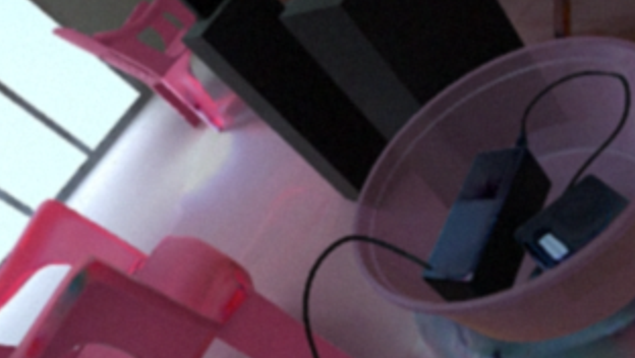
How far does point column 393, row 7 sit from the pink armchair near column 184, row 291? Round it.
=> 0.51 m
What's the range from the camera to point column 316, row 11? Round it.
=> 0.55 m
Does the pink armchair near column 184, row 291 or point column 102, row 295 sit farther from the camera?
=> The pink armchair near column 184, row 291
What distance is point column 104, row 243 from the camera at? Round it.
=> 0.95 m
